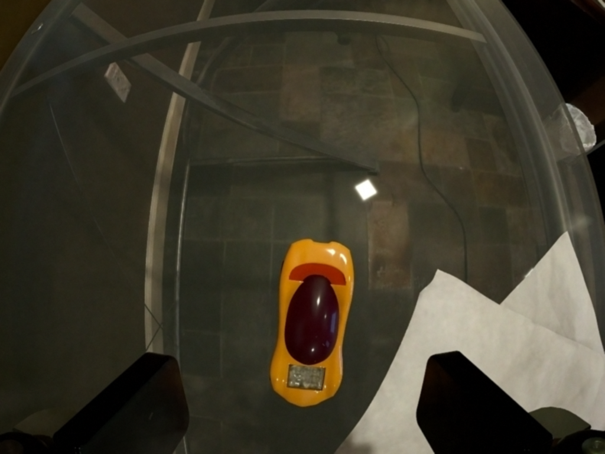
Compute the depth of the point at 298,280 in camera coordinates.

113mm.

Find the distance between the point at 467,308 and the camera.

121mm.

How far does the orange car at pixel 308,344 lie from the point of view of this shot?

103mm.

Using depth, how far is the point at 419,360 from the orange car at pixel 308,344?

56mm.

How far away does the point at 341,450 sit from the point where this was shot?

107mm.

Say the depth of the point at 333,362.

106mm.

